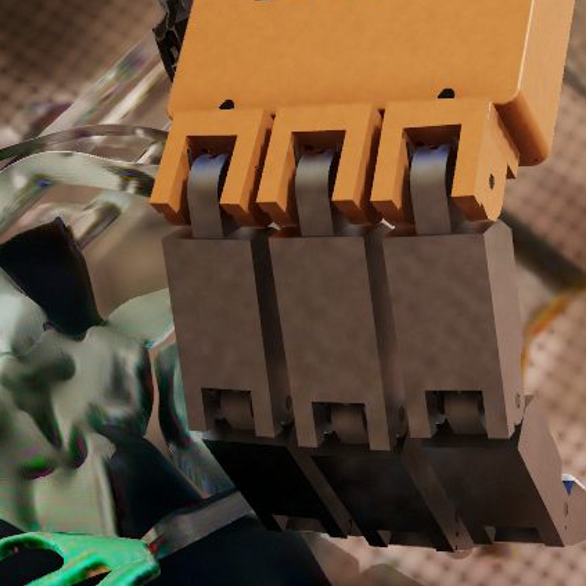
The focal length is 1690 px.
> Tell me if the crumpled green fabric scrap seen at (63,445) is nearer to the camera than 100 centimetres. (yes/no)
yes
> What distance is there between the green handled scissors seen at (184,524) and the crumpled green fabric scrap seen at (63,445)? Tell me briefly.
About 5.6 centimetres, straight-line.
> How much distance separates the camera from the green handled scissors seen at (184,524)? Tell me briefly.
Close to 62.3 centimetres.
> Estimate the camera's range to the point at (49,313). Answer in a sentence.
It's about 67.1 centimetres away.
